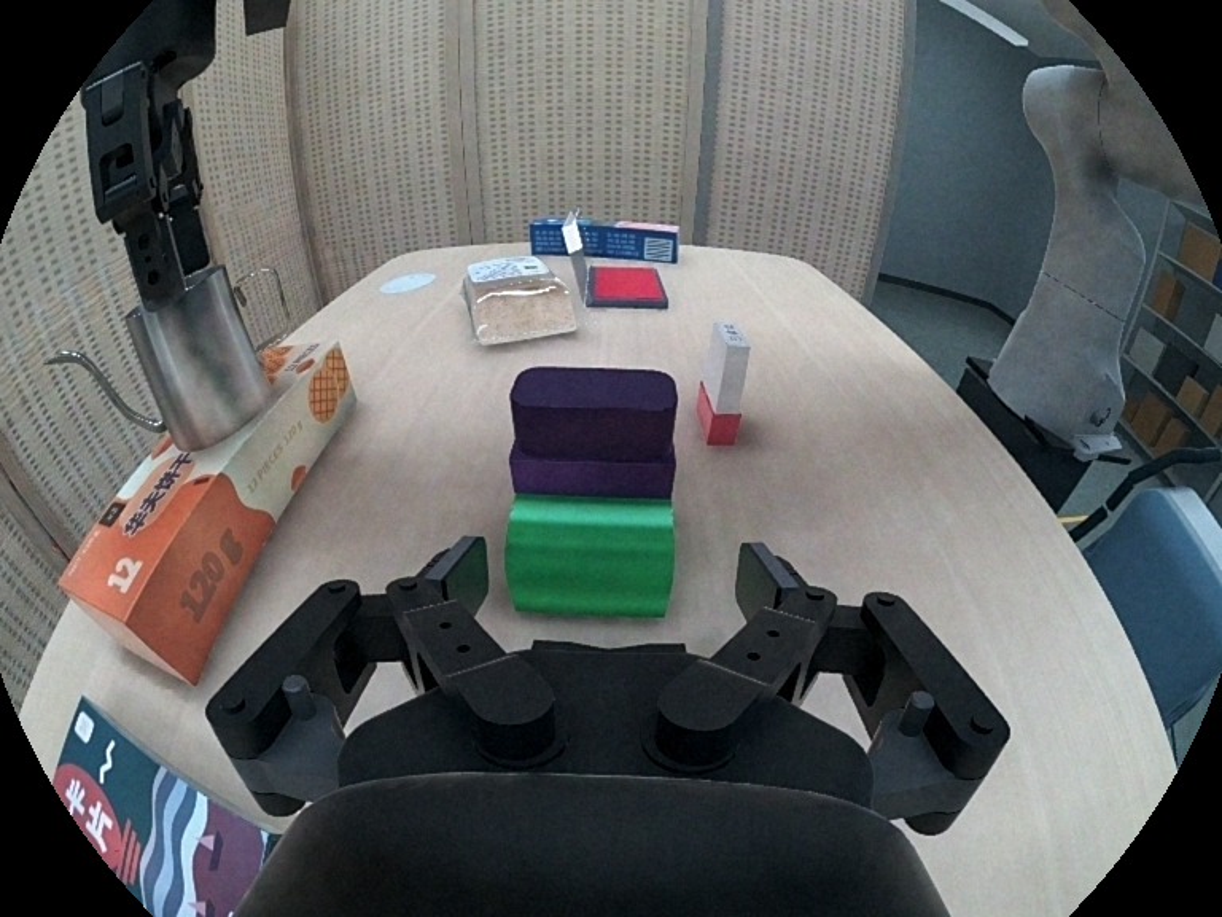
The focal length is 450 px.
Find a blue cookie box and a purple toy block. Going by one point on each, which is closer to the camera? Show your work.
Blue cookie box: at (635, 234), depth ≈ 55.0 cm
Purple toy block: at (597, 424), depth ≈ 15.3 cm
Compare the depths: 15.3 < 55.0
Answer: purple toy block
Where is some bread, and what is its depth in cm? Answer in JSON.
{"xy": [500, 303], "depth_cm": 33.7}
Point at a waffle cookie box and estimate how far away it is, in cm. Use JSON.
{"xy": [190, 564], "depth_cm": 13.1}
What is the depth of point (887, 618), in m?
0.085
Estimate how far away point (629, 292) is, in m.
0.440
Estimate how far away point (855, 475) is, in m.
0.244
